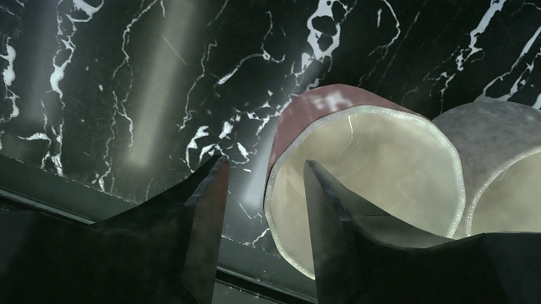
Could you work out how far sideways the hand must move to line up with the spot at (x=198, y=15) (millimeters)?
left: 48
so is the spot at (x=0, y=155) left of the tool tip or what
yes
In this picture, the spot at (x=146, y=38) is left of the gripper or right?
left
